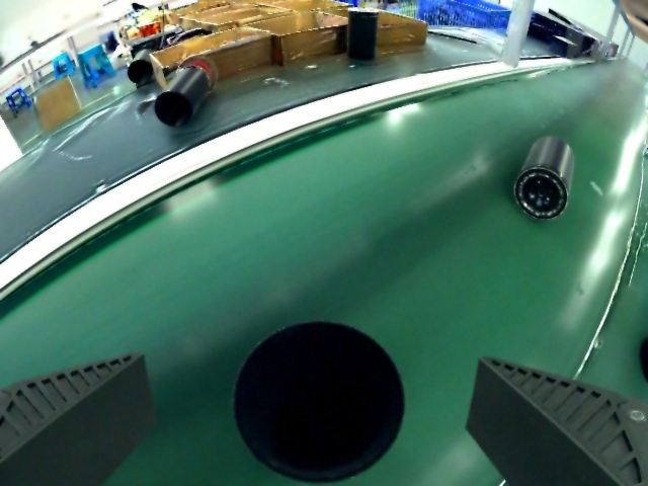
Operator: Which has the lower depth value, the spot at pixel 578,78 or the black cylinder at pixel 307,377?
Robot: The black cylinder at pixel 307,377, by the look of it.
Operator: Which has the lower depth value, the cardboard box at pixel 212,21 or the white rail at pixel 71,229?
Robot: The white rail, by the look of it.
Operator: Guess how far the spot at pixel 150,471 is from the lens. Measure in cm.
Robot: The camera is 14.3 cm from the spot at pixel 150,471.
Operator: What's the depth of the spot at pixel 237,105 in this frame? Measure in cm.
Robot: Roughly 42.3 cm from the viewpoint.
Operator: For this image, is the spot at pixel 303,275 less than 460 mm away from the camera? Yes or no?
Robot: Yes
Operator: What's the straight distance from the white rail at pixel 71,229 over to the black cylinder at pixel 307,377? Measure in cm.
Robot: About 31.0 cm.
